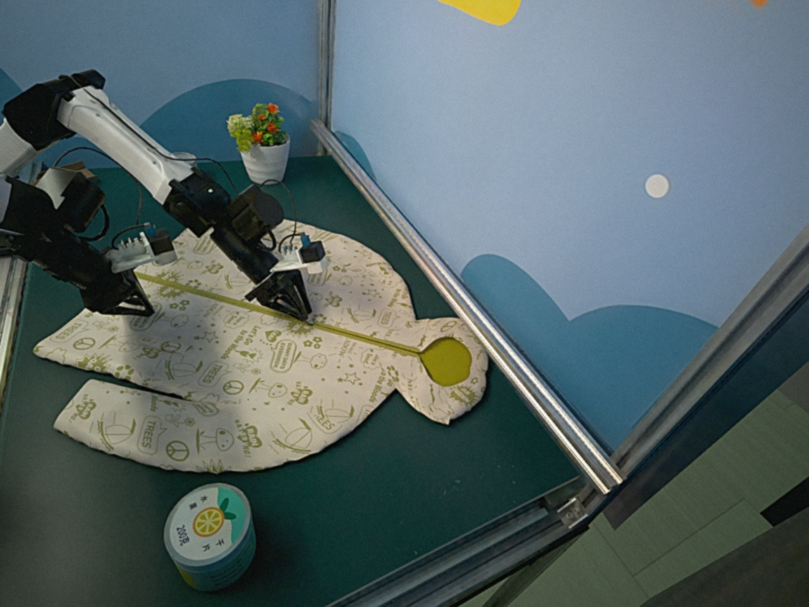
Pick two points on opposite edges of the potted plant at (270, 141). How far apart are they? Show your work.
Actual span ~ 13.6 cm
Opposite edges: (241, 154), (287, 134)
Apparent span = sqrt((287 - 241)**2 + (154 - 134)**2) = 50 px
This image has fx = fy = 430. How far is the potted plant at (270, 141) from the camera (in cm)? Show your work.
Depth = focal length * actual span / apparent span = 430 * 13.6 / 50 = 117.0 cm
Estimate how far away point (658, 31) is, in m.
0.443
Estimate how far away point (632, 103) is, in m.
0.483
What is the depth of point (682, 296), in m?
0.480
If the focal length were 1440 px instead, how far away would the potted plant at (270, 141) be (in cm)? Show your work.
Depth = focal length * actual span / apparent span = 1440 * 13.6 / 50 = 391.7 cm
